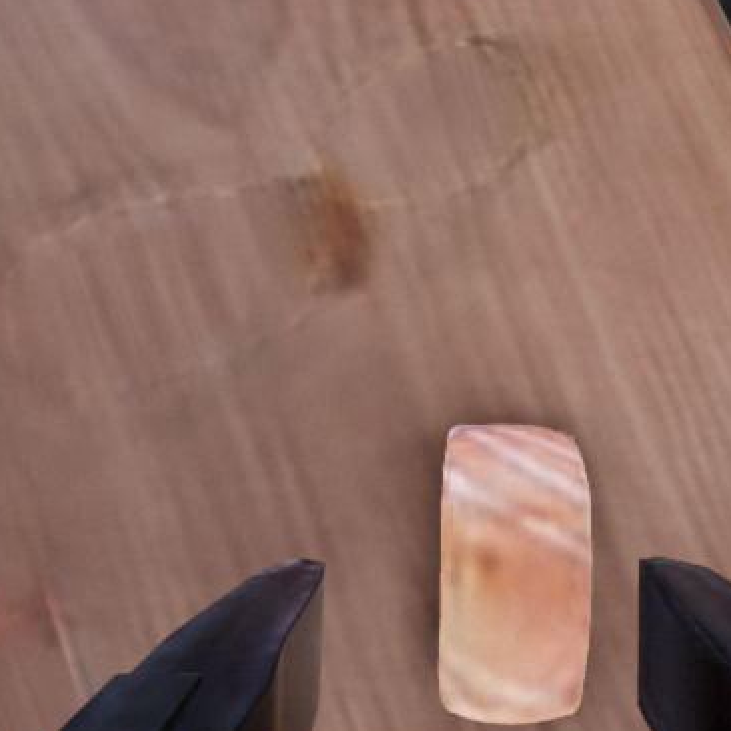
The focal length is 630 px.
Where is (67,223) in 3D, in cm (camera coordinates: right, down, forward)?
(-6.9, -3.5, 15.7)

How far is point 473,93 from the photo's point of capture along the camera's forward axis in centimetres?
13.9

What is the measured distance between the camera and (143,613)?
158 mm

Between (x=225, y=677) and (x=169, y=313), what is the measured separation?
94mm

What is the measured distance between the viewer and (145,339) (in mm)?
155

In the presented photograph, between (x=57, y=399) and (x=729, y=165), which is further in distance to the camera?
(x=57, y=399)

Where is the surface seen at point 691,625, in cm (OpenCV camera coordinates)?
(4.2, 3.3, 8.1)

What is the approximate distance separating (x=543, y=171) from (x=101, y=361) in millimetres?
111

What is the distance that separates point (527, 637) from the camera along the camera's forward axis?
0.387 feet

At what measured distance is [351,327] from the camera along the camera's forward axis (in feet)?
0.480

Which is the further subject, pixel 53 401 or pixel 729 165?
pixel 53 401

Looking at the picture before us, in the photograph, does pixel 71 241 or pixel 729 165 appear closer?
pixel 729 165

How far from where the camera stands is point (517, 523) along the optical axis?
11.7 centimetres

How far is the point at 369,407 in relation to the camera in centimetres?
14.7

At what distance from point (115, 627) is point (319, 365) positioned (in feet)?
0.238

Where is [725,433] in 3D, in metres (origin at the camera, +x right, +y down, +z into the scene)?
(0.080, 0.015, 0.133)

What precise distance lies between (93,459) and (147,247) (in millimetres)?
50

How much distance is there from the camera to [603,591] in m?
0.140

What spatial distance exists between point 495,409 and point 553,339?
0.020 meters

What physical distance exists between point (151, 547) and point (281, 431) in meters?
0.038

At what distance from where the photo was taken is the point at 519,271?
0.456 ft
